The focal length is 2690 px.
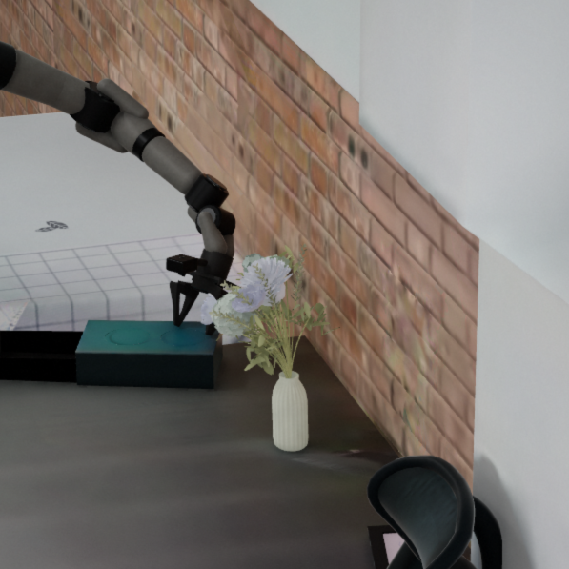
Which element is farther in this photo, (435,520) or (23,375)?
(23,375)

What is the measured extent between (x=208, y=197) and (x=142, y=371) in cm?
34.5

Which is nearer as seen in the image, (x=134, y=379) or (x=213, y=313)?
(x=213, y=313)

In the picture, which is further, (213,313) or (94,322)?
(94,322)

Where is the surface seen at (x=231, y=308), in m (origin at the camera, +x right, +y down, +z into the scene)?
(-0.088, 0.039, 4.424)

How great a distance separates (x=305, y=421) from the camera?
449.4 cm

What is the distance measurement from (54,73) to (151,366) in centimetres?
58.7

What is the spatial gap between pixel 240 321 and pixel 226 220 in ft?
1.550

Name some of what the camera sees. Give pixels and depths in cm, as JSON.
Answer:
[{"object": "teal drawer box", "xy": [118, 362], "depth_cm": 474.8}, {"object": "white ribbed vase", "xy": [284, 414], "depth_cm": 447.5}]

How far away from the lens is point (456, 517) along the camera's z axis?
10.951 ft

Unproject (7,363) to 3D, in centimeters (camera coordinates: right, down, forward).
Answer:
(-49.3, 14.0, 478.2)

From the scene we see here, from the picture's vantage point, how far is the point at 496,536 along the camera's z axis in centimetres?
342.2

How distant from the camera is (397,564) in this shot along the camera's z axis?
11.968ft

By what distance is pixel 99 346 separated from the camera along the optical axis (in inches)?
187.68

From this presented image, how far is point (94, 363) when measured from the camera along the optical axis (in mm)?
4753

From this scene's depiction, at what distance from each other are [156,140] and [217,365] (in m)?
0.439

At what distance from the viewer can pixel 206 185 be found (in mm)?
4852

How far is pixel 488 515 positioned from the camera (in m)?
3.412
